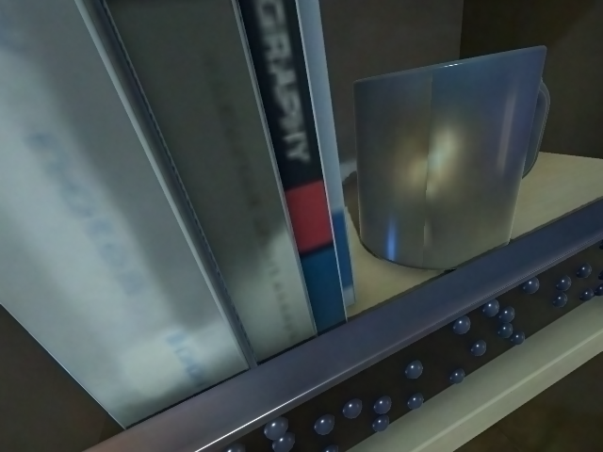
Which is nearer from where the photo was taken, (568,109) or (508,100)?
(508,100)

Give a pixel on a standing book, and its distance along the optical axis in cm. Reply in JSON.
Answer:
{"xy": [195, 131], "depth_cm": 5.6}

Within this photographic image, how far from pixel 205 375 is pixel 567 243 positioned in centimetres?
11.9

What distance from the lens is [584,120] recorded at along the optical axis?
0.724ft

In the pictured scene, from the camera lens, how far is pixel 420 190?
0.404 feet

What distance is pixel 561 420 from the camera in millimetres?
330

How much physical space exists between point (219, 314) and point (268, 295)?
0.053 ft

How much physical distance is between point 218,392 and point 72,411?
0.069 metres

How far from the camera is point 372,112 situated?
0.125 metres

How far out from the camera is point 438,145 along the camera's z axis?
4.43 inches

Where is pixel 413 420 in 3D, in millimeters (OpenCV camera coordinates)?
(36, 62, 83)

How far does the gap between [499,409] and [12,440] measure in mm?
144

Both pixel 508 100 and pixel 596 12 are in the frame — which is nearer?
pixel 508 100

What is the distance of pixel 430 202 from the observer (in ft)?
0.405

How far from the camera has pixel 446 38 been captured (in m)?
0.260

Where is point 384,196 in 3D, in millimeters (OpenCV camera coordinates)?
(44, -16, 136)

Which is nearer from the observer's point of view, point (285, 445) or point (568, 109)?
point (285, 445)

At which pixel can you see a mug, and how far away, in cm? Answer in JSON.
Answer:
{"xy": [471, 156], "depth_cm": 11.2}

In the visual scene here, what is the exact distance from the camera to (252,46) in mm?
60
